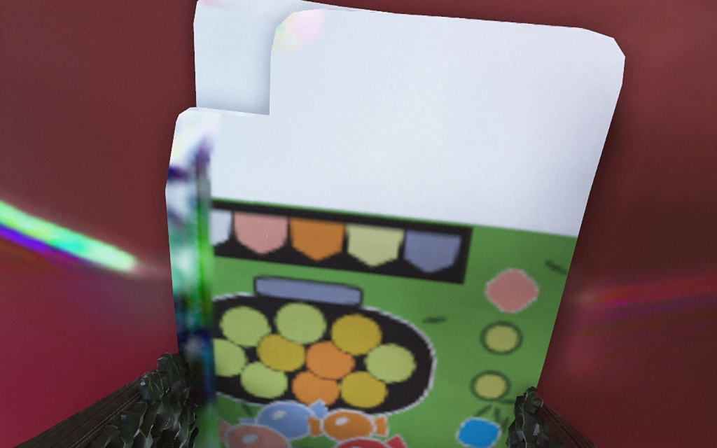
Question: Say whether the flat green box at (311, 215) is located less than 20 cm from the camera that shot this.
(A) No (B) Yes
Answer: (B) Yes

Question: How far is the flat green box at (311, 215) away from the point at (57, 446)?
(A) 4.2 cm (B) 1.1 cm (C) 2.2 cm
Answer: (A) 4.2 cm

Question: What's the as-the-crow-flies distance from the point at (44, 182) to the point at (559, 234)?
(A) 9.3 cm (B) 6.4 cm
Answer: (A) 9.3 cm

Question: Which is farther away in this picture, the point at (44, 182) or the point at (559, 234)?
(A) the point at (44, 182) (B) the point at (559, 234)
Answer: (A) the point at (44, 182)

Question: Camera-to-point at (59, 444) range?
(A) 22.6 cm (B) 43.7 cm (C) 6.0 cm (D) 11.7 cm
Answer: (C) 6.0 cm

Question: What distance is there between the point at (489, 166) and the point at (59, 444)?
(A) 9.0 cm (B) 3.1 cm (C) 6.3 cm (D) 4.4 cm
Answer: (C) 6.3 cm

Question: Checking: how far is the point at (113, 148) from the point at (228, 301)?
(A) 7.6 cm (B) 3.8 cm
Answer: (B) 3.8 cm

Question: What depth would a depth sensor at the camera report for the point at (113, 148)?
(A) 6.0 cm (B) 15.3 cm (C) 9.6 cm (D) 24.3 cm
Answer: (C) 9.6 cm

